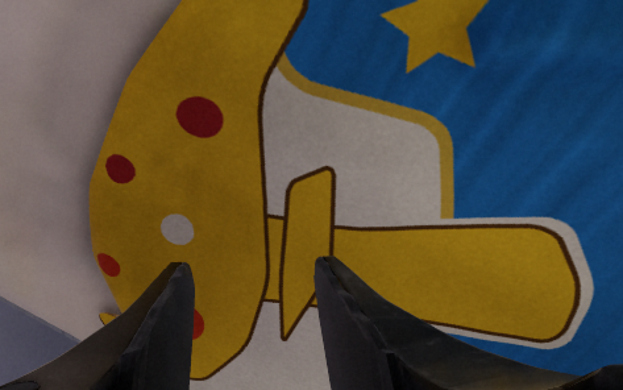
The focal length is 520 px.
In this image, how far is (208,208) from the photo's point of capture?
0.202m

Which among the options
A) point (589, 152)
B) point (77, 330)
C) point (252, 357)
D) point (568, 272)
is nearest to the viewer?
point (589, 152)

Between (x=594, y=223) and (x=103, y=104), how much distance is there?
17.5cm

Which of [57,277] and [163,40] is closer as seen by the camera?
[163,40]

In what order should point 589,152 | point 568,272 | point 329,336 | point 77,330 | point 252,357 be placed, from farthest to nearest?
point 77,330 → point 252,357 → point 568,272 → point 589,152 → point 329,336

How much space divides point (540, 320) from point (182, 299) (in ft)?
0.458

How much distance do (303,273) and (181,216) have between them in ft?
0.177

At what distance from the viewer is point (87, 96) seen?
0.635 ft

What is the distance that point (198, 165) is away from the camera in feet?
0.638

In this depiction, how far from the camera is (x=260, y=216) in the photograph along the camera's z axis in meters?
0.200

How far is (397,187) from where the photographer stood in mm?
185

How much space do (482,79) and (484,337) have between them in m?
0.100

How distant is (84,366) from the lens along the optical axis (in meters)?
0.073

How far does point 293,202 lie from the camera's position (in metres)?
0.195

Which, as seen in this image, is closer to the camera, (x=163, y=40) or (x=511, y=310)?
(x=163, y=40)

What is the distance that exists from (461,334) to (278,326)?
0.241ft

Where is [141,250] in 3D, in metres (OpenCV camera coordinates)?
(-0.072, 0.024, 0.213)

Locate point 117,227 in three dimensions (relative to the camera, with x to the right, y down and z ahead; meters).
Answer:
(-0.079, 0.013, 0.206)

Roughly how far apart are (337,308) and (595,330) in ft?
0.426

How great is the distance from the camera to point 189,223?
0.207 meters

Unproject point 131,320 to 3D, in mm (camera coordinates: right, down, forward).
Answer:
(-34, 24, 94)

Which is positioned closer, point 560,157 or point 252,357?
point 560,157

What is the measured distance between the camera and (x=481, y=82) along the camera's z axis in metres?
0.164
